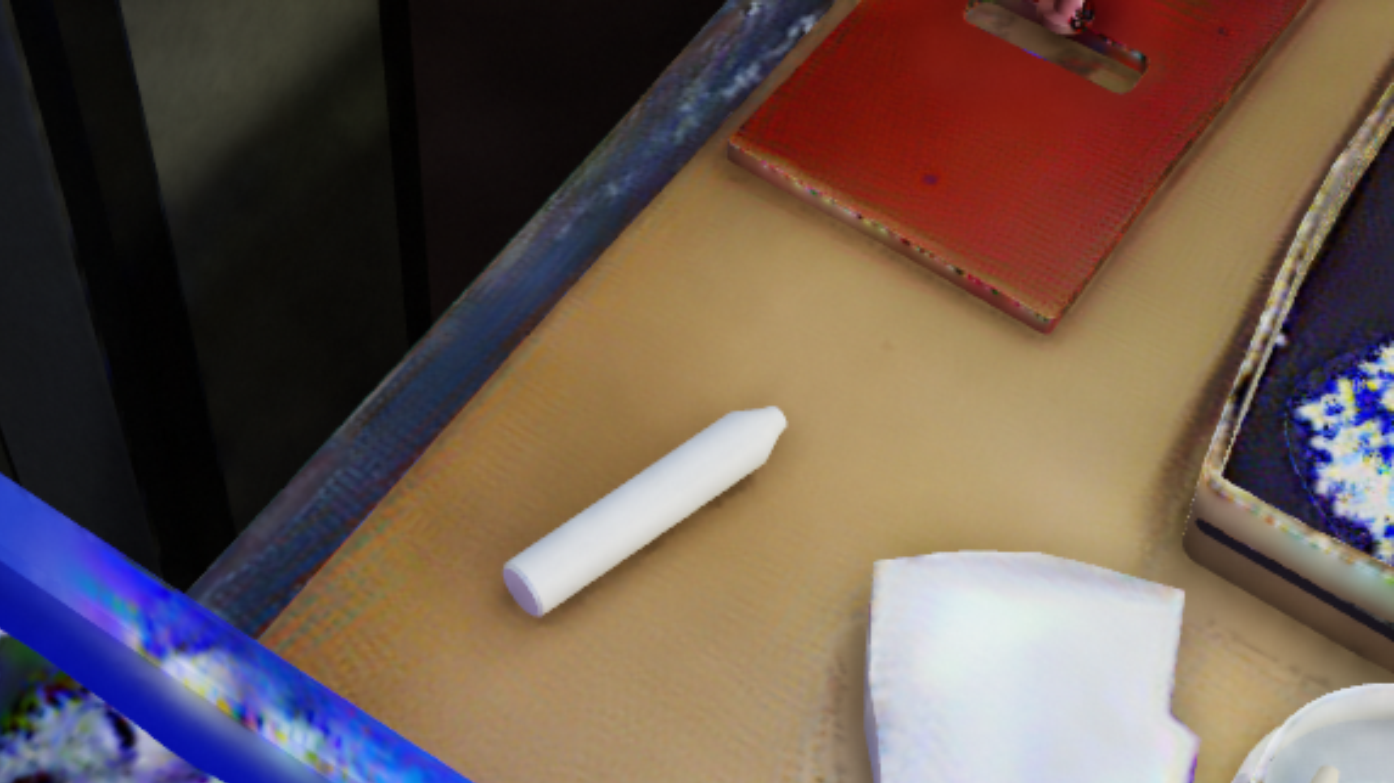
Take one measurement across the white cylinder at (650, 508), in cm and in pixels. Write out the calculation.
Physical size: about 1.4 cm
Edges: (630, 479), (664, 529)
Size in pixels = sqrt((664 - 630)^2 + (529 - 479)^2) = 60 px
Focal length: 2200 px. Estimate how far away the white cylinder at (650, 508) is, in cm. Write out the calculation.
Distance = focal length * physical size / size in pixels = 2200 * 1.4 / 60 = 51.3 cm
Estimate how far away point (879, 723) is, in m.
0.48
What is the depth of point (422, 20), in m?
1.68
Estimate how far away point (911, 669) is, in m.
0.48
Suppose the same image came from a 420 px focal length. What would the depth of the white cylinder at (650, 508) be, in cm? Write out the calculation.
Distance = focal length * physical size / size in pixels = 420 * 1.4 / 60 = 9.8 cm
